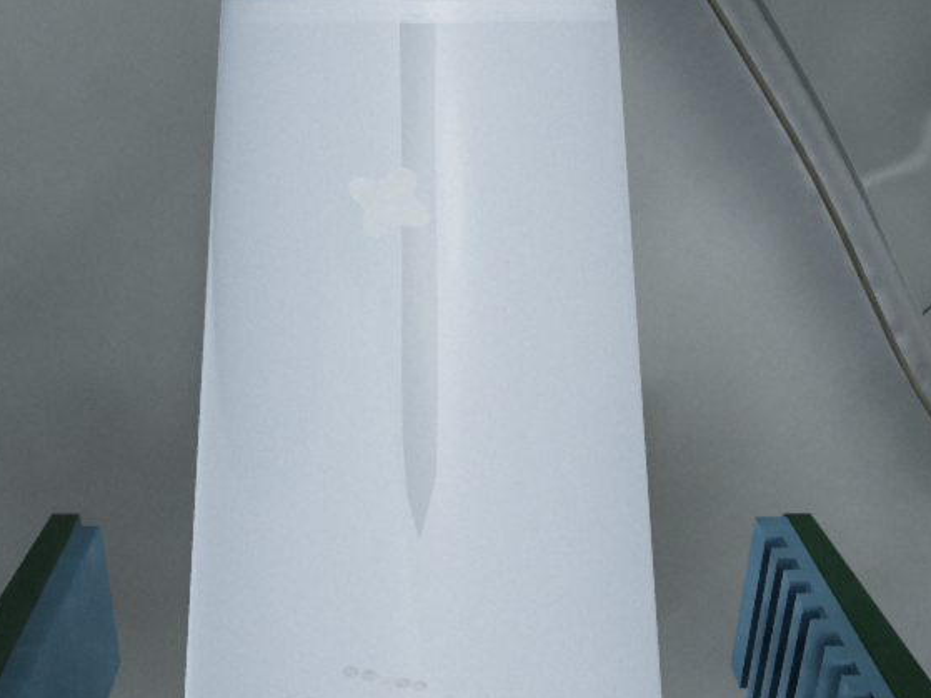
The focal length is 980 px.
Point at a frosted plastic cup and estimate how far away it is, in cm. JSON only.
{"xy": [427, 470], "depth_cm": 10.8}
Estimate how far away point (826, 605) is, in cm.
10.7
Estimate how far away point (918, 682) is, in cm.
9.7
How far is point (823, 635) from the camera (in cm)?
10.3
